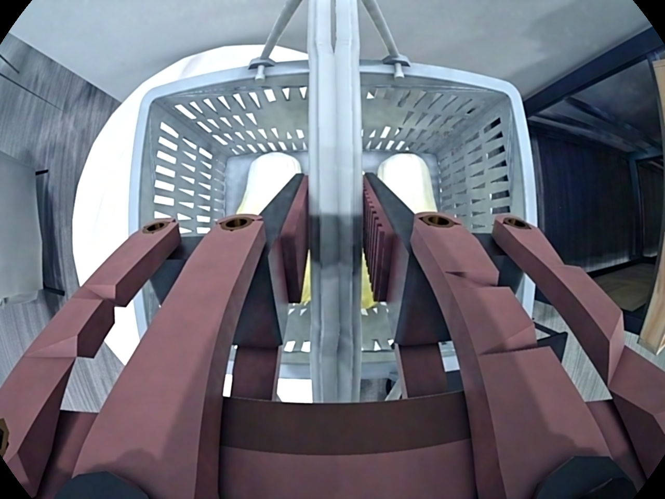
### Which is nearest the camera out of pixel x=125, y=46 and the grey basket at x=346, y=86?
The grey basket at x=346, y=86.

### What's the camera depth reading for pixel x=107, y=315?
26 mm.

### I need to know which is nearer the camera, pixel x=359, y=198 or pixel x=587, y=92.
Pixel x=359, y=198.

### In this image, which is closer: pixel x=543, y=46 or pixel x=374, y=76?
Pixel x=374, y=76.

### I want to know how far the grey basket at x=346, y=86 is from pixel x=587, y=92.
1017 mm.

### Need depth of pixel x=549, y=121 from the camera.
765 mm.

